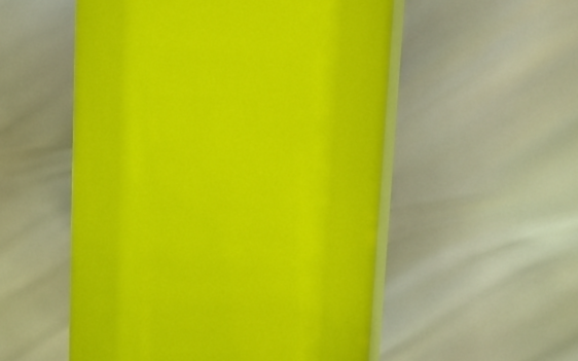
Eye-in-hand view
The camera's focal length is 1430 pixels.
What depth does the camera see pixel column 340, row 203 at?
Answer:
4.8 inches
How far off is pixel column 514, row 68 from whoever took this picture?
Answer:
8.5 inches
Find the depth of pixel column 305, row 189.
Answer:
4.8 inches
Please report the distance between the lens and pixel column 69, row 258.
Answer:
8.7 inches
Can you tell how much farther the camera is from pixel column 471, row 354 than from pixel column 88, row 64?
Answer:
4.0 inches
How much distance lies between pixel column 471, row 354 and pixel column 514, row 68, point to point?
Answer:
1.8 inches
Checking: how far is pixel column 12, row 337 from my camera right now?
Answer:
8.8 inches
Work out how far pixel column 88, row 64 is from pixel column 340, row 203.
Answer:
1.0 inches
